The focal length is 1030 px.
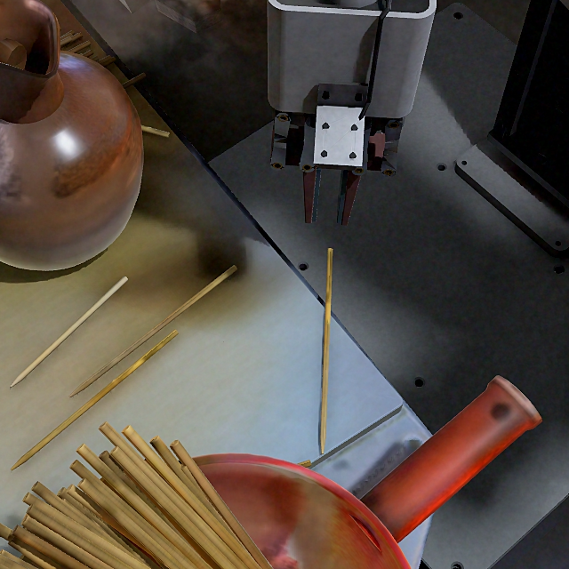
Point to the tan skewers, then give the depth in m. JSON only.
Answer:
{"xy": [175, 497], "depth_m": 0.550}

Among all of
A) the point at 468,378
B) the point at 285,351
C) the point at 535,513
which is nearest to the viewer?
the point at 285,351

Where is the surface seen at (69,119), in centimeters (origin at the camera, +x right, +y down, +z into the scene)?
(-13.4, -10.3, 64.2)

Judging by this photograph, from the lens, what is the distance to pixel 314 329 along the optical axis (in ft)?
2.33

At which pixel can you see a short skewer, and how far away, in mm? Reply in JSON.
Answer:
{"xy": [164, 342], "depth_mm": 699}

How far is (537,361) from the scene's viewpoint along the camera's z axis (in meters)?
1.10

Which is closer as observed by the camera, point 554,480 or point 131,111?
point 131,111

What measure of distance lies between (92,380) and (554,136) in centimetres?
64.1

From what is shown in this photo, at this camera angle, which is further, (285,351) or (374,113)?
(285,351)

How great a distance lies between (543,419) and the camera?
1.06 meters

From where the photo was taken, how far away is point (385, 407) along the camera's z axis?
682 millimetres

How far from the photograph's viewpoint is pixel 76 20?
0.86 metres

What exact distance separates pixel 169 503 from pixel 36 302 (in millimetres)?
230

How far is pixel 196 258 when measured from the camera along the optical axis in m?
0.74

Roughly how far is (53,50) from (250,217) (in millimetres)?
224

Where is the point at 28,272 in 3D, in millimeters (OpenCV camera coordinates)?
(-182, -9, 731)

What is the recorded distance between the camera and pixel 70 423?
0.67m

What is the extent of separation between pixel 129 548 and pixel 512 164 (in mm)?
806

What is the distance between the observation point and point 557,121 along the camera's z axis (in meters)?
1.09
